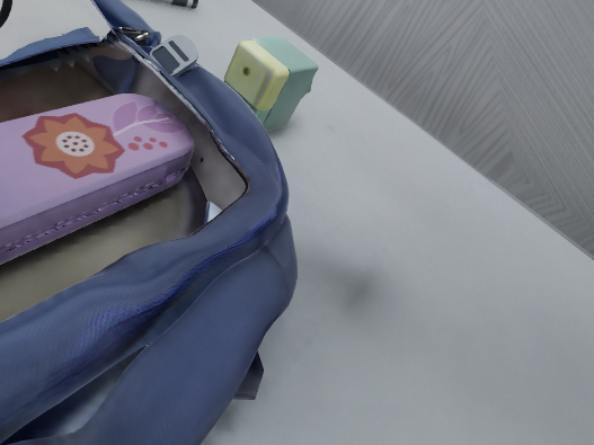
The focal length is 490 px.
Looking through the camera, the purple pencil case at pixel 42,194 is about 25.2 centimetres away.
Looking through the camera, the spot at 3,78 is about 29.0 centimetres away.
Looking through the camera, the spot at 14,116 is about 32.9 centimetres away.
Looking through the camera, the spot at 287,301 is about 25.6 centimetres away.
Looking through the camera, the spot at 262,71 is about 42.5 centimetres away.
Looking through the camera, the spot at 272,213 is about 26.3 centimetres away.
